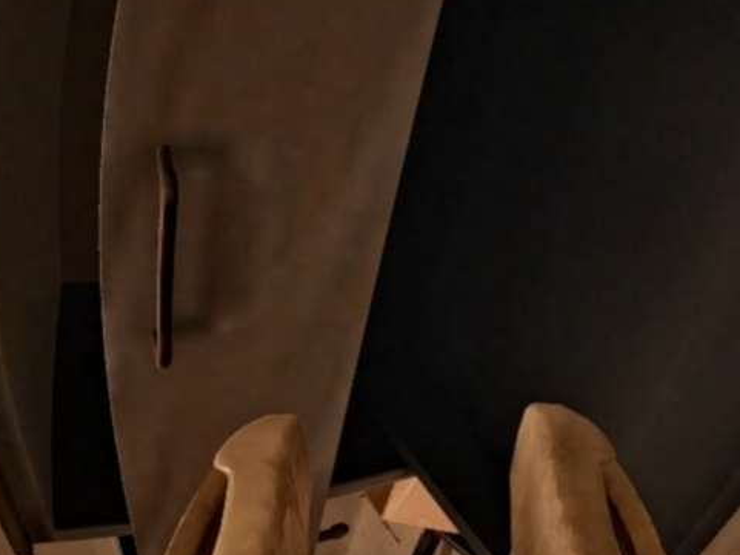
the depth at point (310, 357) (cm)? Tell me briefly.
=> The distance between the lens and point (310, 357) is 29.2 cm.
Let me know the depth of point (611, 243). [cm] Tell me briefly.
=> From the lens, point (611, 243) is about 39.1 cm away.
If you stretched a string from point (611, 243) straight to point (120, 288), how long would it be (cm)? Tell me briefly.
=> As the crow flies, point (611, 243) to point (120, 288) is 36.3 cm.
